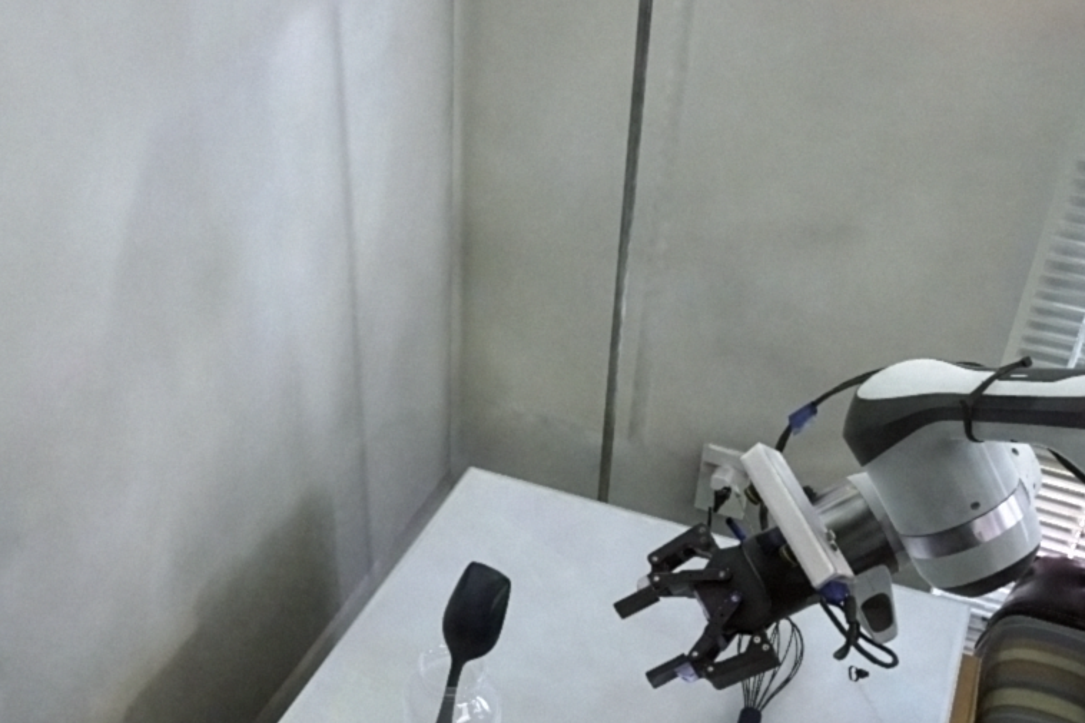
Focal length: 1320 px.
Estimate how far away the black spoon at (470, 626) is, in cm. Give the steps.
Physical span ≈ 5.2 cm
Opposite edges: (442, 617), (499, 636)
Span in the image = sqrt((499 - 442)^2 + (636 - 617)^2) = 60 px
Depth = focal length * physical span / span in the image = 1320 * 5.2 / 60 = 114.4 cm
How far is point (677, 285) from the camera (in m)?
1.822
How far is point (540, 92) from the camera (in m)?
1.746
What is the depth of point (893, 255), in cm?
167.0
